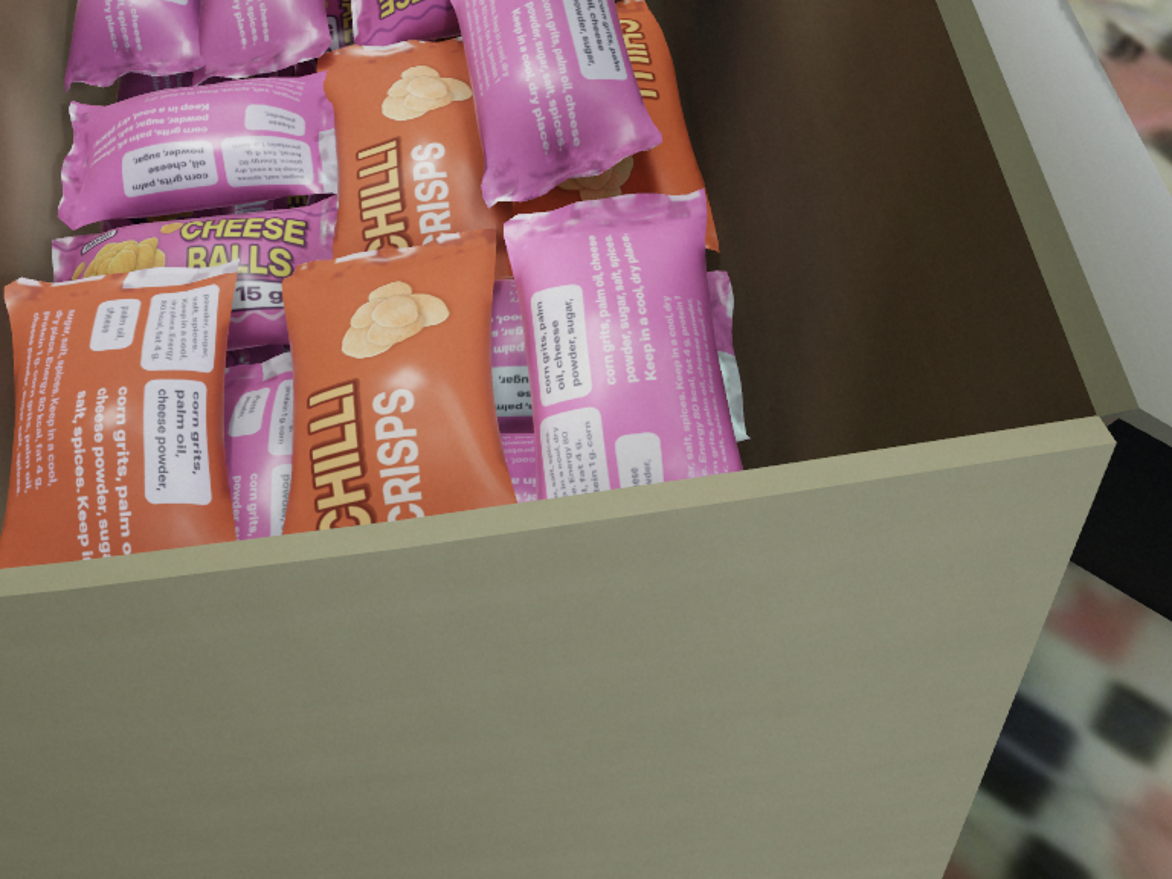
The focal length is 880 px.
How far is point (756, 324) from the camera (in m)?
0.314
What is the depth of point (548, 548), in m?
0.129
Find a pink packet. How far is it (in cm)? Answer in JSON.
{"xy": [585, 363], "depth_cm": 29.3}
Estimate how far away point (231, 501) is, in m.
0.322
